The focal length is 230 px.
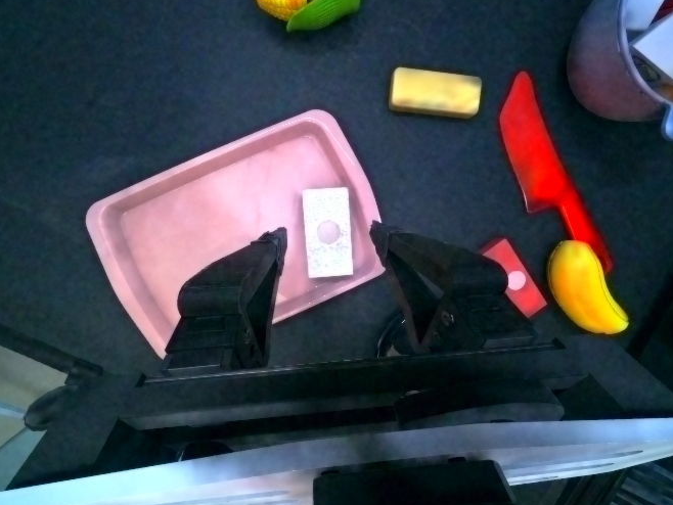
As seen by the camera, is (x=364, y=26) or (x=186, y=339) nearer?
(x=186, y=339)

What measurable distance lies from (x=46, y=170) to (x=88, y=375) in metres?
0.178

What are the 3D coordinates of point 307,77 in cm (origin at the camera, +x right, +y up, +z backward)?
(-2.6, 15.0, -18.4)

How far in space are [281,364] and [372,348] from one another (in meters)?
0.087

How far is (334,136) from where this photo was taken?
0.594 feet

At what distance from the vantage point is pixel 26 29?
154 mm

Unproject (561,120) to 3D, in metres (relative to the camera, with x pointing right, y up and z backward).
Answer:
(0.205, 0.124, -0.214)

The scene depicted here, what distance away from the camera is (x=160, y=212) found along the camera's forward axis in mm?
184

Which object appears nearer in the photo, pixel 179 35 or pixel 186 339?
pixel 186 339

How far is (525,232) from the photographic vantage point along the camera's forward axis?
22.7cm

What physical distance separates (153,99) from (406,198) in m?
0.230

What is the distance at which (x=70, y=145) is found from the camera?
0.559 ft

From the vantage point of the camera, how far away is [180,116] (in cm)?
17.7

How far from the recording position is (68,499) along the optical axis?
0.038 m

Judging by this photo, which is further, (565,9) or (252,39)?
(565,9)

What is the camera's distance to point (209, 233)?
0.191 meters

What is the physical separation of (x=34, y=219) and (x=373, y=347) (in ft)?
1.034

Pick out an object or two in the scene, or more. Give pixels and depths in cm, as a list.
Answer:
- round container [616, 82]: 16.7 cm
- white rectangular block [323, 216]: 17.9 cm
- yellow banana [582, 277]: 20.3 cm
